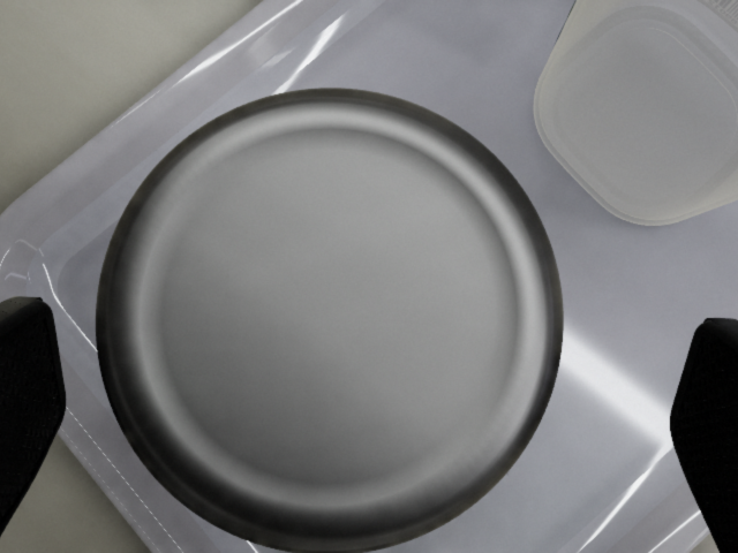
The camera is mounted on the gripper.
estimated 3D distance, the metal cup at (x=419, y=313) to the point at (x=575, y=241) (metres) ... 0.14
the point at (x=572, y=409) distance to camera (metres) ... 0.22
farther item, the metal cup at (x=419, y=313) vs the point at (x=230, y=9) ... point at (x=230, y=9)
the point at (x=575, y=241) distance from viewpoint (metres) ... 0.23
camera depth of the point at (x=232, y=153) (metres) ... 0.10
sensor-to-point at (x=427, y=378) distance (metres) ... 0.10
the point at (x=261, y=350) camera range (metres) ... 0.10
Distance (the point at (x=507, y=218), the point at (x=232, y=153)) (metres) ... 0.04
